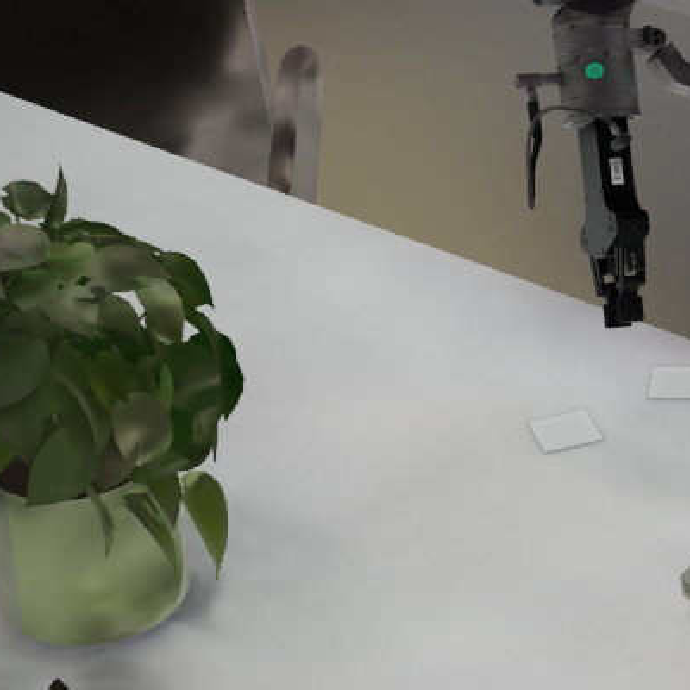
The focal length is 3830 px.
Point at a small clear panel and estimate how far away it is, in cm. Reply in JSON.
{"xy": [675, 383], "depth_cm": 302.9}
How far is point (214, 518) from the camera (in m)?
2.79
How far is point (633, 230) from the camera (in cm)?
275.2
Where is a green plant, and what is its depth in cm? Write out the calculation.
Pixel: (95, 476)
Opposite edges: (2, 212), (170, 613)
Size in the image = √((170 − 2)² + (613 − 212)²) = 435 px
Actual size ≈ 31.8 cm
Distance = focal length × actual size ÷ size in the image = 3830 × 31.8 ÷ 435 = 280.0 cm
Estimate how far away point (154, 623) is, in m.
2.80
